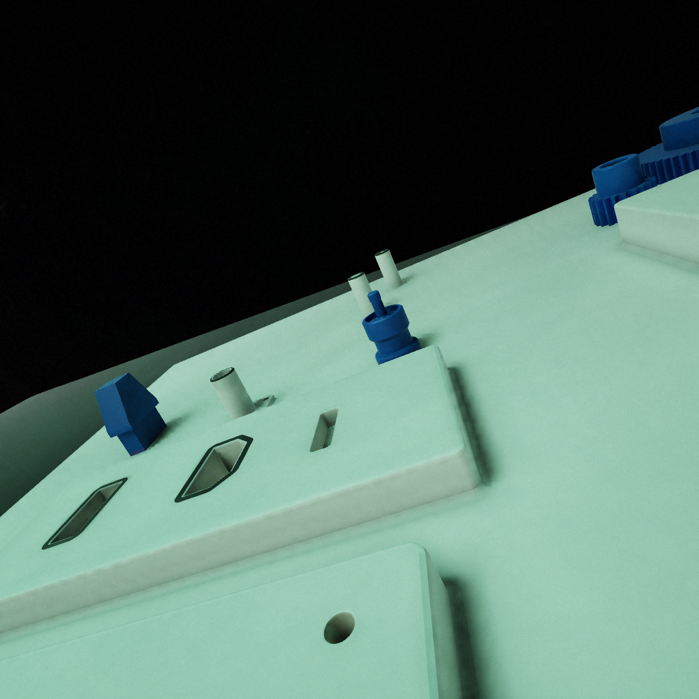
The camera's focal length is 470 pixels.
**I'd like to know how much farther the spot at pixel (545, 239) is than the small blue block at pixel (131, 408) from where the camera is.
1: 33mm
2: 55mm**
1: 33mm

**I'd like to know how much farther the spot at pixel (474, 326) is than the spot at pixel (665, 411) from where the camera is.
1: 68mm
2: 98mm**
1: 68mm

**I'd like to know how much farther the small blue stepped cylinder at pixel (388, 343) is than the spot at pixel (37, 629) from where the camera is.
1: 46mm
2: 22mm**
1: 46mm

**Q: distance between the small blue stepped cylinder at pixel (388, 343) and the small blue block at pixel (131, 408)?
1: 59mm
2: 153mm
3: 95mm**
3: 95mm

